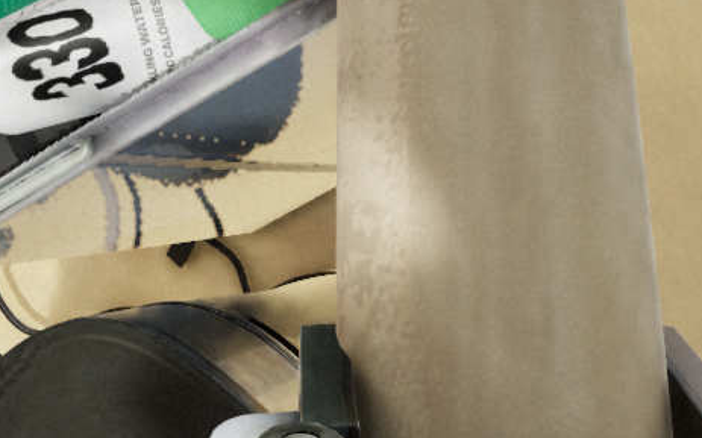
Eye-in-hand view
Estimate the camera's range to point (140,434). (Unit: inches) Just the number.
13.9
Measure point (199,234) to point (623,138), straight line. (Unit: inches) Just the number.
17.6
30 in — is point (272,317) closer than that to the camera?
yep
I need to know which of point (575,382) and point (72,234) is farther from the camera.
point (72,234)
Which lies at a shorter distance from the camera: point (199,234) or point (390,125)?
point (390,125)
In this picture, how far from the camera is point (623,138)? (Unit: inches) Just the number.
6.3
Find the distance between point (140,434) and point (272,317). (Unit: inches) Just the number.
3.8
